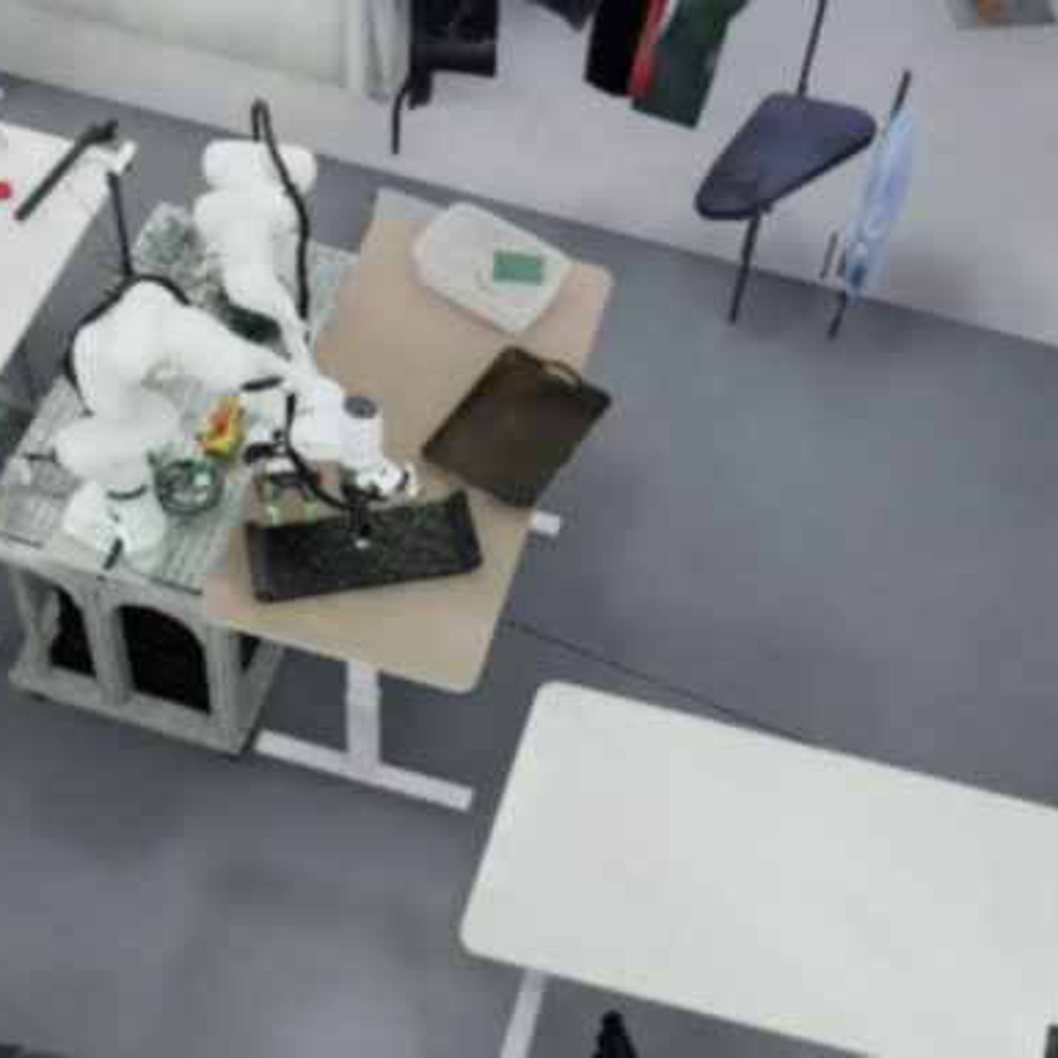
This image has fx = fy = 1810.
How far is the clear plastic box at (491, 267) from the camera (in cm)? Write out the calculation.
Real size ≈ 34.0 cm
Opposite edges: (425, 231), (550, 300)
Apparent size = √((550 − 425)² + (300 − 231)²) = 143 px
Distance = focal length × real size / apparent size = 1810 × 34.0 / 143 = 430.3 cm
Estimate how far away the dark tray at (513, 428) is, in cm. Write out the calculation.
Real size ≈ 28.0 cm
Opposite edges: (468, 390), (564, 464)
Apparent size = √((564 − 468)² + (464 − 390)²) = 121 px
Distance = focal length × real size / apparent size = 1810 × 28.0 / 121 = 418.8 cm
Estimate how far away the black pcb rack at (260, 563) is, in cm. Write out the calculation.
Real size ≈ 48.3 cm
Opposite edges: (248, 564), (476, 530)
Apparent size = √((476 − 248)² + (564 − 530)²) = 231 px
Distance = focal length × real size / apparent size = 1810 × 48.3 / 231 = 378.5 cm
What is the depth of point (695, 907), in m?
3.44
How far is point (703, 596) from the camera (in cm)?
488.9
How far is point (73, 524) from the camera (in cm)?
396.7
